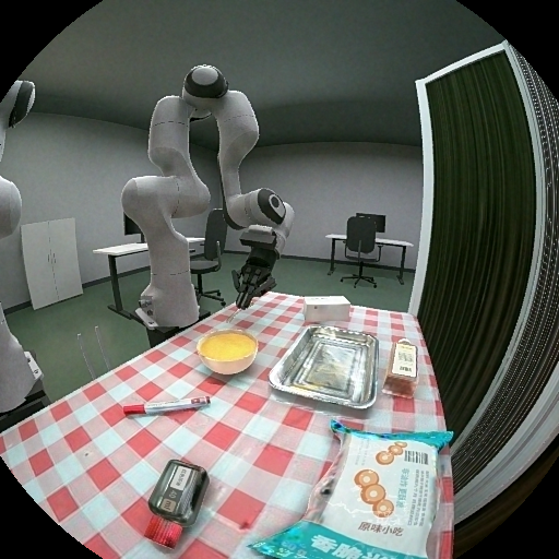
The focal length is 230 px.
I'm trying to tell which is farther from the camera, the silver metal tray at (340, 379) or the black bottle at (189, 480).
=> the silver metal tray
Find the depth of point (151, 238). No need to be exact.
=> 48cm
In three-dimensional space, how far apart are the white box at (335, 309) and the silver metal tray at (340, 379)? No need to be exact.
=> 27cm
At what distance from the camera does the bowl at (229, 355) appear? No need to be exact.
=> 39cm
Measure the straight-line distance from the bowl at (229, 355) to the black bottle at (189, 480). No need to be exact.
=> 24cm
